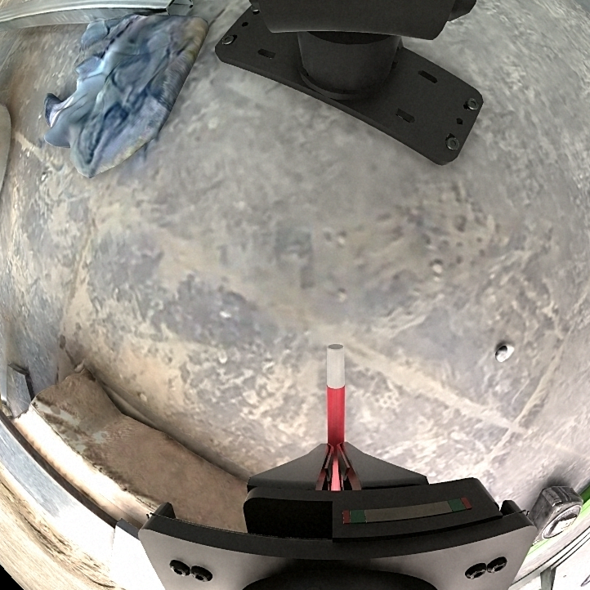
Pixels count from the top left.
From the camera, how far is the point at (456,332)? A rough figure will do.
About 19cm from the camera.

Give the depth of the long metal bar near (144,5) relative to the camera. A rough figure will do.
I'd say 15cm.

I'd like to know how much farther the long grey tile near (98,524) is than the point at (422,24) from where the camera is. A rough figure will do.
The gap is 9cm.

What's the camera depth reading for the tape measure near (552,502)? A rough figure will do.
The depth is 18cm.

Now find how far the long metal bar near (144,5) is from the tape measure near (552,502). A rough figure will do.
roughly 61cm

Can you tell me whether the point at (315,462) or the point at (507,208) is closer to the camera?
The point at (315,462).

I need the actual distance from the long grey tile near (98,524) to the blue rag near (123,113), not the on-screen one. A rough figure will do.
My estimate is 32cm.

What's the camera's distance to the blue rag near (123,113)? A rough figure will do.
Depth: 18cm.

